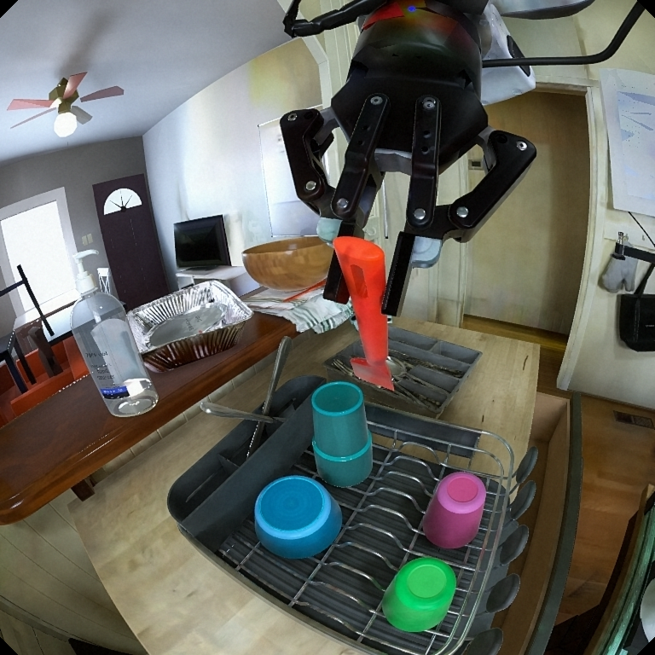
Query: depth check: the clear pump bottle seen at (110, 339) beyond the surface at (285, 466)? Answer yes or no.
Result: No
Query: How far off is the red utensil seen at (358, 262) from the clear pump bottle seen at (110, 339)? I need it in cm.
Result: Roughly 41.2 cm.
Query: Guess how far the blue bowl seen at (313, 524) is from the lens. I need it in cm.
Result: The depth is 31.2 cm.
